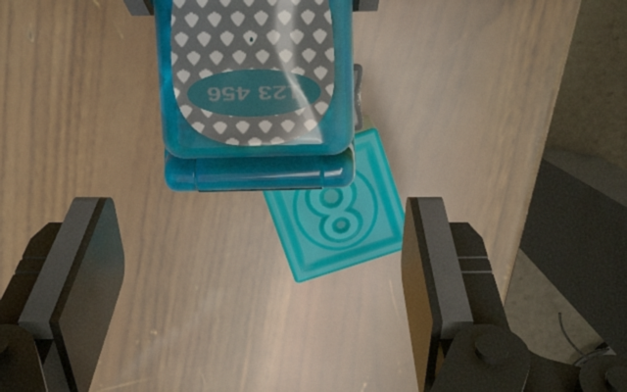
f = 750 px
- How far is pixel (313, 55) from the end of the gripper fingers?
- 5.4 centimetres
- how far is the hand from pixel (238, 160) at the finger tips
- 4.5 centimetres
- From the tips of the fingers, how far is it to pixel (108, 101)?
- 23.3 centimetres
